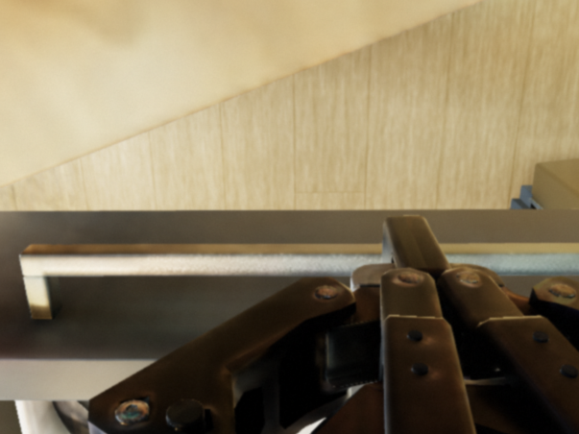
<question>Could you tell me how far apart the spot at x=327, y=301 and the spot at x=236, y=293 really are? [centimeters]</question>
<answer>14.8cm</answer>
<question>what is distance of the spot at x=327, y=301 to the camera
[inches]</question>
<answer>4.6in</answer>
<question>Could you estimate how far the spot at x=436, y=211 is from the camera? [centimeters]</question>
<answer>35.5cm</answer>
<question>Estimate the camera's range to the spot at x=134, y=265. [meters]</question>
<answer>0.229m</answer>
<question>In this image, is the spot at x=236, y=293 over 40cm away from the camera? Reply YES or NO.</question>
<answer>NO</answer>
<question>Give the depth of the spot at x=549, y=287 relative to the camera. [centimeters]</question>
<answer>12.1cm</answer>
